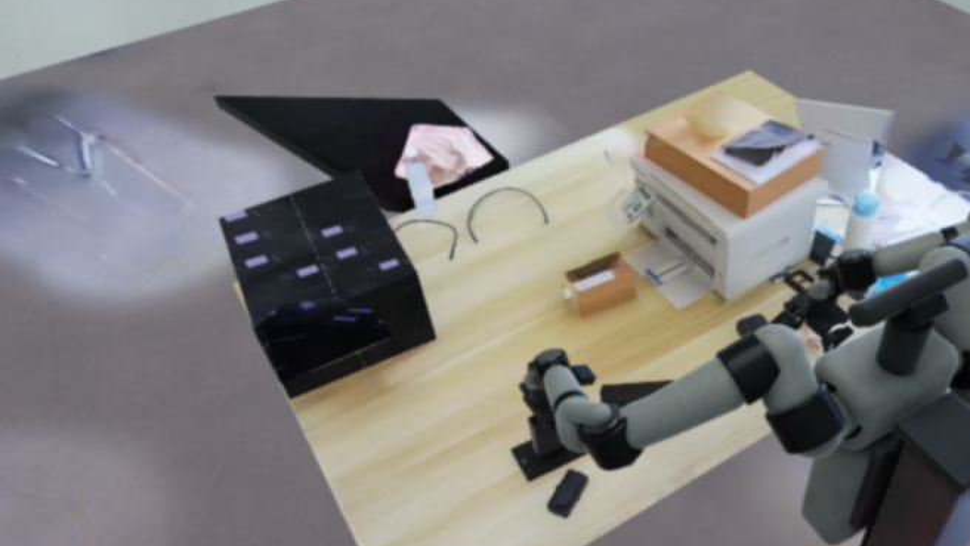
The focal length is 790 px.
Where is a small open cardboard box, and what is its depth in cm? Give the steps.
Pixel: (586, 295)
Endpoints: (565, 296), (633, 270)
Size in pixels = sqrt((633 - 565)^2 + (296 - 270)^2) = 73 px
Actual size: about 18.5 cm
Depth = focal length * actual size / size in pixels = 790 * 18.5 / 73 = 200.2 cm
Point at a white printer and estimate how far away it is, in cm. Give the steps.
Pixel: (679, 225)
Endpoints: (627, 225), (808, 251)
Size in pixels = sqrt((808 - 627)^2 + (251 - 225)^2) = 183 px
Actual size: about 46.9 cm
Depth = focal length * actual size / size in pixels = 790 * 46.9 / 183 = 202.5 cm
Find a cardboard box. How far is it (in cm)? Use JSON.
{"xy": [706, 120], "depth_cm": 197.5}
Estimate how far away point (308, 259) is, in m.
1.89
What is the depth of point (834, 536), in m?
1.35
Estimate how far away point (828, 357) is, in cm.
115.1
